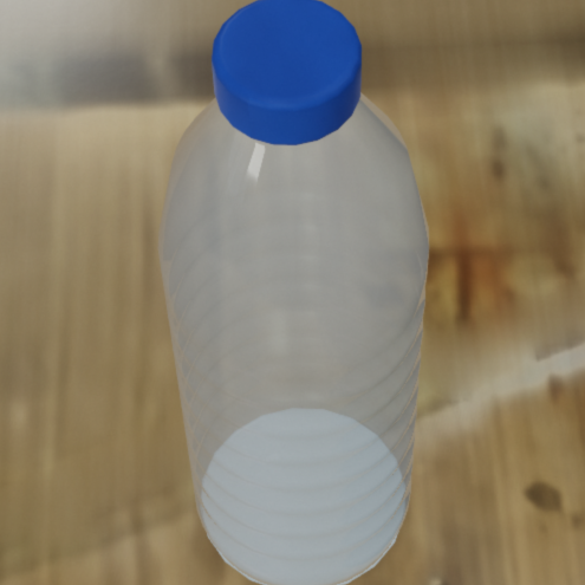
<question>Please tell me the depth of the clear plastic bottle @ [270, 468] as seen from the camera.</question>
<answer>432 mm</answer>
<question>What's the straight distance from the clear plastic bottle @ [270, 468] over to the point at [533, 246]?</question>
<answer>165 mm</answer>
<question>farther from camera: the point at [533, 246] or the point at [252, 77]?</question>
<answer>the point at [533, 246]</answer>
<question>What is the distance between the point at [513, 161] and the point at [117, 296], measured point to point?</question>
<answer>139 mm</answer>
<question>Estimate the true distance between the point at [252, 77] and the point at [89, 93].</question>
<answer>268 mm</answer>
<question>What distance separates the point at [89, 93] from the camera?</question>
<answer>602 mm</answer>
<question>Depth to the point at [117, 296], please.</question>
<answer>556 mm</answer>
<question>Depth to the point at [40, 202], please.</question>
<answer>577 mm</answer>
